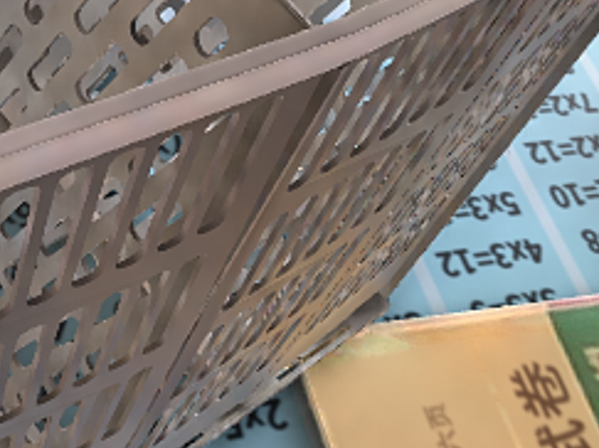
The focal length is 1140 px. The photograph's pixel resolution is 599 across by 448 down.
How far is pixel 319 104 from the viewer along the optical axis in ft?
0.68

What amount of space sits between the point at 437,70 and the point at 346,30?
2.24 inches

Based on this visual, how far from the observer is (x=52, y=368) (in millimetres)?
349

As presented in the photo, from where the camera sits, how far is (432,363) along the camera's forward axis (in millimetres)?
485

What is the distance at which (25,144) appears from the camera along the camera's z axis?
15.7 cm

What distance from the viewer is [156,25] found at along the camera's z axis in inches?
14.44

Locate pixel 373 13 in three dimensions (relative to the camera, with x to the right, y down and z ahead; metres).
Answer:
(0.012, -0.036, 0.194)

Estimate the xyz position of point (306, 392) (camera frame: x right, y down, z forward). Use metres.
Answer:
(0.002, 0.066, 0.462)

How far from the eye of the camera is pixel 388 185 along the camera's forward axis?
29.8 cm

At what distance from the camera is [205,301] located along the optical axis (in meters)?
0.27

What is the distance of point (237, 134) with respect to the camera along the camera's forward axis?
198 mm

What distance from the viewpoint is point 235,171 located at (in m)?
0.23

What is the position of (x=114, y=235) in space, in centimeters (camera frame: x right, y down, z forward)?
(-3.3, 0.2, 20.3)
